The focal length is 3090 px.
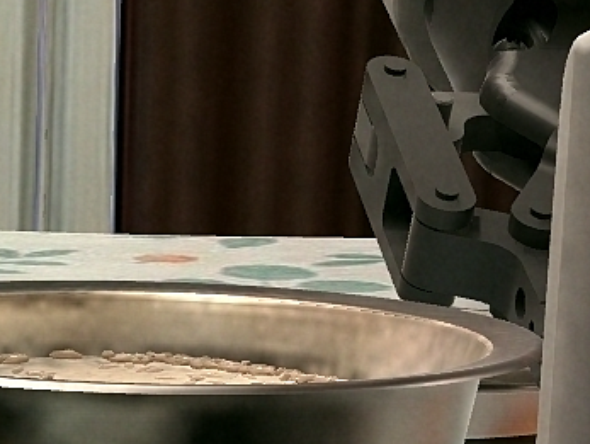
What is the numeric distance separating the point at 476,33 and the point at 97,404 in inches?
9.15

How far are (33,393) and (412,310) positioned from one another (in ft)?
0.370

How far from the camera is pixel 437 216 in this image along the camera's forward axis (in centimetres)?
60.6

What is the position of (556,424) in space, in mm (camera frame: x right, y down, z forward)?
(25, 20, 299)

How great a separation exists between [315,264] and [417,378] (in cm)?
53.5

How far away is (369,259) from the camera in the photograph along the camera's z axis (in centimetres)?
102.1

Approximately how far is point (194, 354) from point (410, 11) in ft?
0.552

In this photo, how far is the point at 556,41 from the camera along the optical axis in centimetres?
67.0

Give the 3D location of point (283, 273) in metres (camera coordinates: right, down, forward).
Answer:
(-0.004, 0.016, 0.986)

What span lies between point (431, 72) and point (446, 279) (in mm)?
129

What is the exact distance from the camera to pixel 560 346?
29.8cm

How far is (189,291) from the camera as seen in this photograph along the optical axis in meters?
0.581

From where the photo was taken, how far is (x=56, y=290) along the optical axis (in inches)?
22.74

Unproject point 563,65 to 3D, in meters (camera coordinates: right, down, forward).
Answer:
(0.058, -0.034, 0.663)

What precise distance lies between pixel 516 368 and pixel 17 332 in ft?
0.384

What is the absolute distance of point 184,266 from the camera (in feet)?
3.271

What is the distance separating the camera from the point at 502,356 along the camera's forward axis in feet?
1.653

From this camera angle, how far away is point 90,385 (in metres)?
0.457
